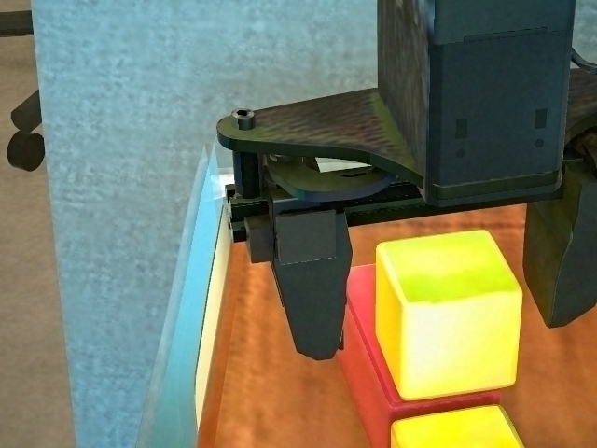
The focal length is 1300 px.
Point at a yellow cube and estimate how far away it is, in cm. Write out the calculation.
Position in the image: (440, 300)
Edges: (439, 234), (459, 393)
Size in pixels = sqrt((459 - 439)^2 + (393 - 234)^2) = 160 px
Real size ≈ 4.0 cm
Depth = focal length * real size / size in pixels = 1300 * 4.0 / 160 = 32.5 cm
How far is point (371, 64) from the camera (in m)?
0.600
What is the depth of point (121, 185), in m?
0.634
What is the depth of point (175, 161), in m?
0.628
